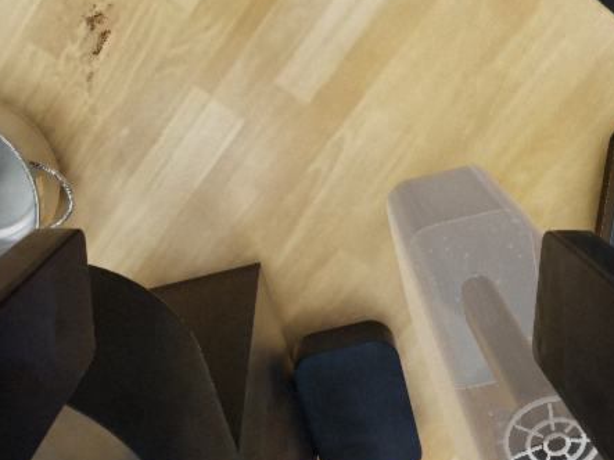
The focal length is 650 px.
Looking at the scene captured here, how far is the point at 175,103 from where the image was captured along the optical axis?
42.7cm

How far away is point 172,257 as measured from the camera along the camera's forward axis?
0.470 m

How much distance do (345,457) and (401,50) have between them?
0.301m

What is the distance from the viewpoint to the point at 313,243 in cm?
46.8

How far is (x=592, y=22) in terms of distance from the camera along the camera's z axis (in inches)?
16.22

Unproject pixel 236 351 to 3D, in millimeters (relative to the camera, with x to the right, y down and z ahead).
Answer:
(-39, 67, 367)

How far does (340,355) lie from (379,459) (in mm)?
96

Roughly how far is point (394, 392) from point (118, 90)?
11.26 inches

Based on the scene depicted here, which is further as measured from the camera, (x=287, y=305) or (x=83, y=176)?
(x=287, y=305)

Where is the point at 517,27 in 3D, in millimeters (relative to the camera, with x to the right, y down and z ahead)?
(135, -130, 412)

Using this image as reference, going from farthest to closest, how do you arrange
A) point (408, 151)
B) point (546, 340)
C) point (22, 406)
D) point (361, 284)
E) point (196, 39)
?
point (361, 284) → point (408, 151) → point (196, 39) → point (546, 340) → point (22, 406)

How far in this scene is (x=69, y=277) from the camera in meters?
0.093

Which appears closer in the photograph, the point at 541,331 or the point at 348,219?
the point at 541,331

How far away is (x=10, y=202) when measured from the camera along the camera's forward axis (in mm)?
450

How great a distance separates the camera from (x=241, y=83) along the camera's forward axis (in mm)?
423

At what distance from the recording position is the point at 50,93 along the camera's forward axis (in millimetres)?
423

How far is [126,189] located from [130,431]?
278 millimetres

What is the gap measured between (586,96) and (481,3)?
0.315ft

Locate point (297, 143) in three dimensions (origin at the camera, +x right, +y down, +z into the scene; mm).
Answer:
(-7, -59, 439)

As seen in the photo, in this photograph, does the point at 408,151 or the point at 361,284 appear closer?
the point at 408,151

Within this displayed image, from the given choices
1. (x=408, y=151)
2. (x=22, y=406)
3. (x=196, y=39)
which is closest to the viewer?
(x=22, y=406)

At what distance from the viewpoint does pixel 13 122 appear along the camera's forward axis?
40.3 cm

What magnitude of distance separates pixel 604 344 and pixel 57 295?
7.0 centimetres
